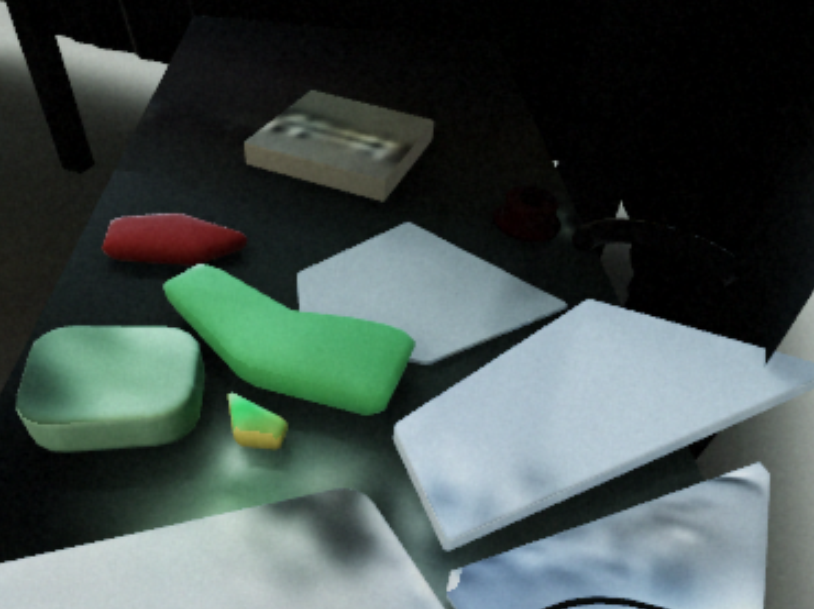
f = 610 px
Tell me which of the small red toy at [172, 247] and the green toy at [364, 381] is more distant from the lens.
A. the small red toy
B. the green toy
-> A
Tell me which of the pale green block at [141, 407] and the flat beige box at [353, 148] is more distant from the lens.
A. the flat beige box
B. the pale green block
-> A
Let's figure out how wide the green toy at [364, 381] is. Measure in centimeters.
-> 2.9 cm
